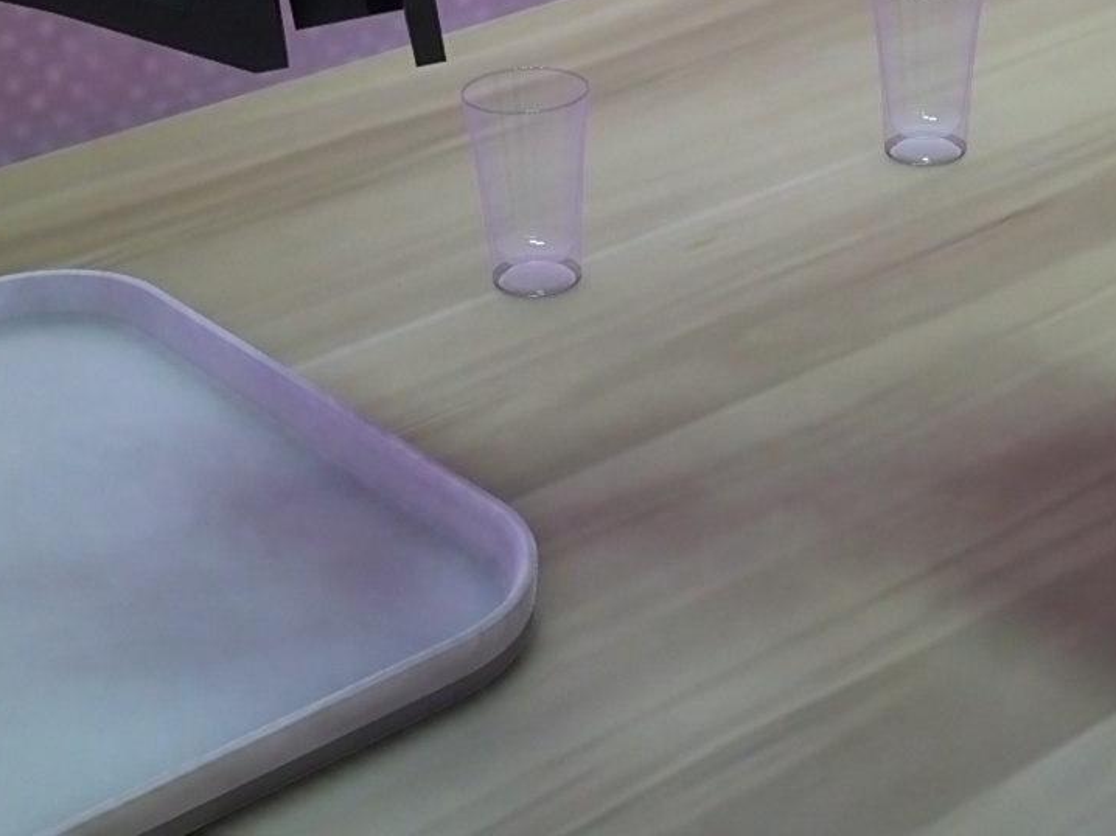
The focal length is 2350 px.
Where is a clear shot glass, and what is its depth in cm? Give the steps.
Pixel: (540, 115)
Edges: (524, 67), (524, 296)
Apparent size = 296 − 67 = 229 px
Physical size ≈ 6.1 cm
Depth = focal length × physical size / apparent size = 2350 × 6.1 / 229 = 62.6 cm
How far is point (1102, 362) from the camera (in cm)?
56.5
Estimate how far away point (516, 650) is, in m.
0.46
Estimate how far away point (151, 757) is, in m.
0.44
